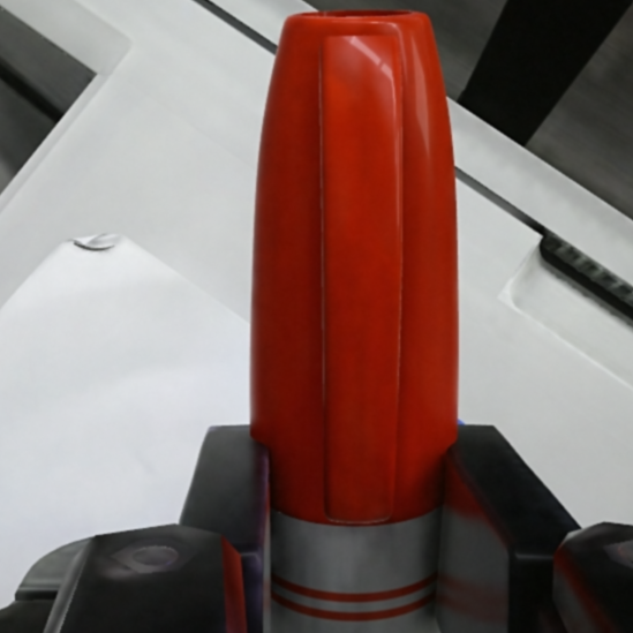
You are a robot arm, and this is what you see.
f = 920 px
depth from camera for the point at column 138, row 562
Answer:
about 2.4 inches
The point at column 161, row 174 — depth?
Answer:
about 11.9 inches
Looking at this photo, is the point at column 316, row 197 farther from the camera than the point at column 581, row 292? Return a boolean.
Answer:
false
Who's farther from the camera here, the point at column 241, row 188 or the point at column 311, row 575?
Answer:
the point at column 241, row 188
